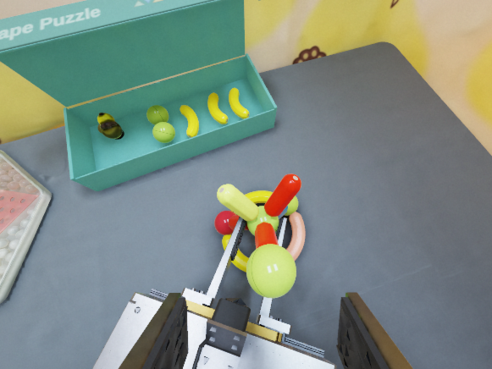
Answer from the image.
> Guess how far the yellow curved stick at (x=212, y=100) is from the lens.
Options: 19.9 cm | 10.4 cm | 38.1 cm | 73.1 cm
38.1 cm
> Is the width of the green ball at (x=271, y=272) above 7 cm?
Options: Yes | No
No
